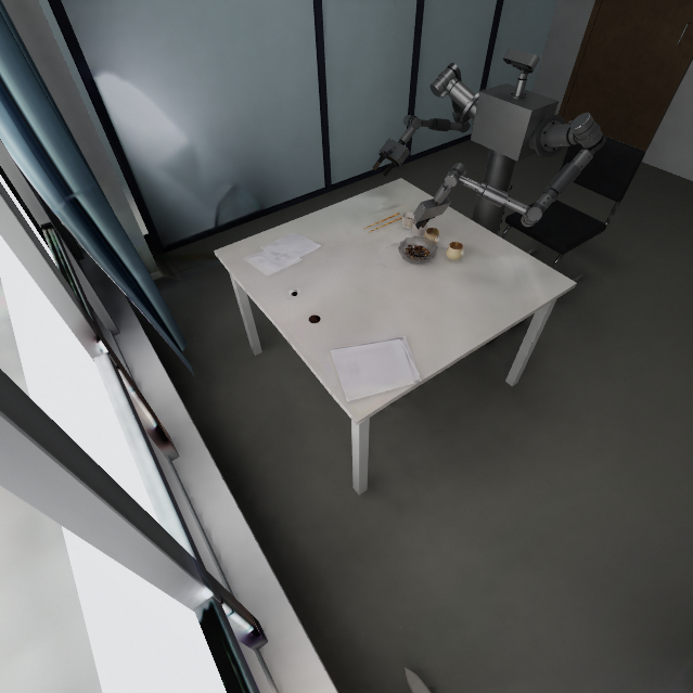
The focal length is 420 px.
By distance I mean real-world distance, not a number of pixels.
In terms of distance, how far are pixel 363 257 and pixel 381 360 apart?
0.645 meters

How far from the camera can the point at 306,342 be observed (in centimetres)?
167.4

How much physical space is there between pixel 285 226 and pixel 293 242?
0.515ft

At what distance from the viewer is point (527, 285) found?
186.6cm

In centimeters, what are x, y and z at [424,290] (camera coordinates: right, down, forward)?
(34.3, -24.8, 186.2)

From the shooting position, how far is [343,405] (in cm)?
147.4

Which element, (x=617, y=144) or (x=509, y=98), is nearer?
(x=509, y=98)

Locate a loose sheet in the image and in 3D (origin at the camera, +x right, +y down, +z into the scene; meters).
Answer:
(297, 242), at (-0.244, -0.521, 2.120)

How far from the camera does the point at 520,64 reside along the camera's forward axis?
1.751 metres

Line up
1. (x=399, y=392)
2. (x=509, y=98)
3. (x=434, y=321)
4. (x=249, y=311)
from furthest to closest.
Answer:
(x=249, y=311) → (x=509, y=98) → (x=434, y=321) → (x=399, y=392)

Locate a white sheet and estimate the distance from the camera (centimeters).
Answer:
(260,261), 201.9 centimeters

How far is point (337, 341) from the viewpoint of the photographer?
65.89 inches

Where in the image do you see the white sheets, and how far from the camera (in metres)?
(381, 360), 1.596 metres

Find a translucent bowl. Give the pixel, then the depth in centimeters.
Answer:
(422, 242), 204.1 centimeters

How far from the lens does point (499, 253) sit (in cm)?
202.6

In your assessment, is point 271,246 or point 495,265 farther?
point 271,246

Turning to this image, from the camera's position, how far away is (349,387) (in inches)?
59.71

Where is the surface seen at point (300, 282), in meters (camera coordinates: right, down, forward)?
(-0.206, -0.289, 1.915)

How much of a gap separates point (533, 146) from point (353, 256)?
0.938 metres

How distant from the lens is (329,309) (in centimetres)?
179.4

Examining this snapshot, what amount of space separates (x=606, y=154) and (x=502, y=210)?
854 mm
